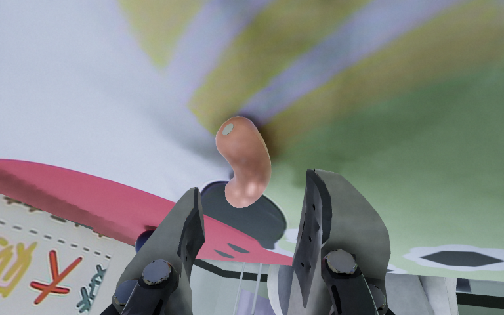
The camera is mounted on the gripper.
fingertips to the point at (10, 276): 42 centimeters
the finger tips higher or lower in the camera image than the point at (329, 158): lower
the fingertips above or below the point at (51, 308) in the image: above
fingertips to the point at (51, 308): 44 centimeters
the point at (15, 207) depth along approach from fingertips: 15 centimeters
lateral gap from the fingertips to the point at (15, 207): left 33 centimeters
